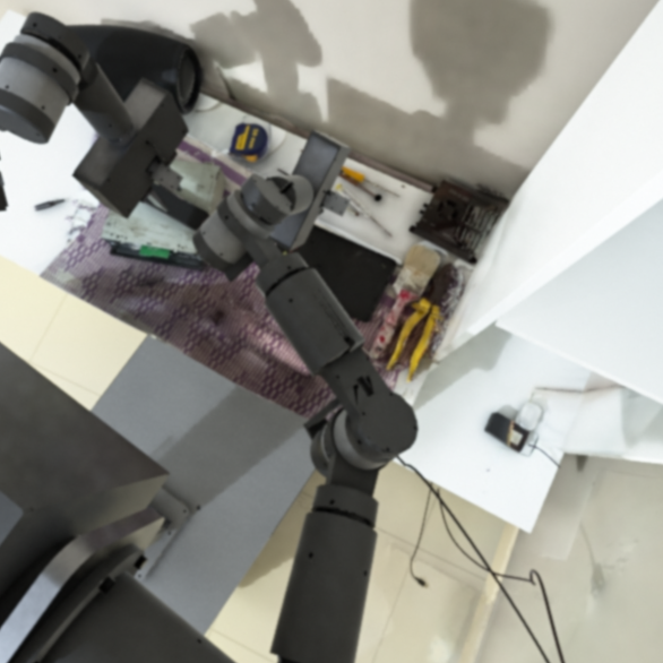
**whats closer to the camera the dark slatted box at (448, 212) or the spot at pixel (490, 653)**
the dark slatted box at (448, 212)

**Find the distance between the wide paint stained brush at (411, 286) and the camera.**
81 cm

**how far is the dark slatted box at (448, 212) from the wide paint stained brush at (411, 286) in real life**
14 cm

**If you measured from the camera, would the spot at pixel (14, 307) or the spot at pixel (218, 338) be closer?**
the spot at pixel (218, 338)

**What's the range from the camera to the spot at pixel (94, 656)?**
30 cm

